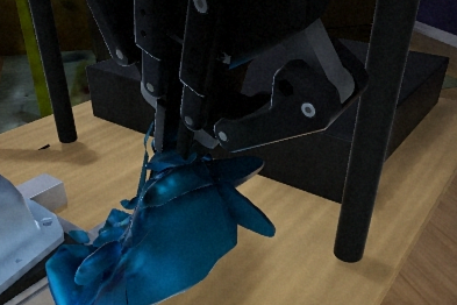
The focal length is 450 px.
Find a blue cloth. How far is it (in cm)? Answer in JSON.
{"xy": [150, 269], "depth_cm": 21.9}
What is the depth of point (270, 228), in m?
0.228
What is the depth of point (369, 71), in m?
0.378
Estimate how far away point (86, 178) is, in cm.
62.8
